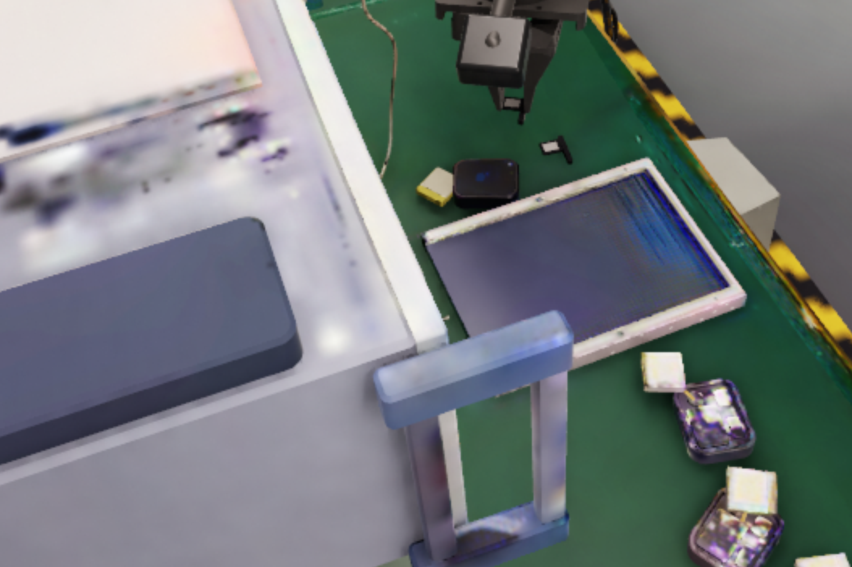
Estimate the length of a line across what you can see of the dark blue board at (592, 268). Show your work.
Real size: about 18.0 cm
Opposite edges: (455, 315), (701, 232)
Size in the image = sqrt((701 - 455)^2 + (315 - 232)^2) = 260 px
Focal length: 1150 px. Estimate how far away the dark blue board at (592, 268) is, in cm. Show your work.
Depth = focal length * real size / size in the image = 1150 * 18.0 / 260 = 79.6 cm
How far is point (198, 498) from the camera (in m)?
0.457
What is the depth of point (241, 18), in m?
0.576
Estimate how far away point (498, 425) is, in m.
0.718
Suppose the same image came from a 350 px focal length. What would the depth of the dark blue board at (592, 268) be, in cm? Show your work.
Depth = focal length * real size / size in the image = 350 * 18.0 / 260 = 24.2 cm
